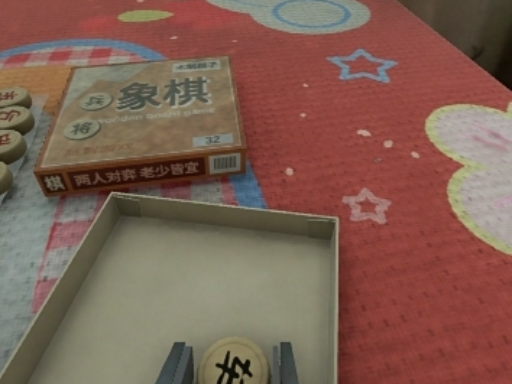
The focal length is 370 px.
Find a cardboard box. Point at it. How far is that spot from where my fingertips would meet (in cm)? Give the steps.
Where the fingertips would meet: at (232, 360), depth ≈ 14.2 cm
Cardboard box: at (130, 106), depth ≈ 25.5 cm
Forward = object depth - fingertip depth = 25.5 - 14.2 = 11.3 cm
Right of the fingertips ≈ -8.0 cm
Down from the fingertips ≈ -12.3 cm
Straight-line distance = √(forward² + right² + down²) = √(11.3² + (-8.0)² + (-12.3)²) = 18.5 cm
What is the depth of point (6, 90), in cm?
27.9
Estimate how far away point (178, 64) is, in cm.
29.7
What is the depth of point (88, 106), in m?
0.255
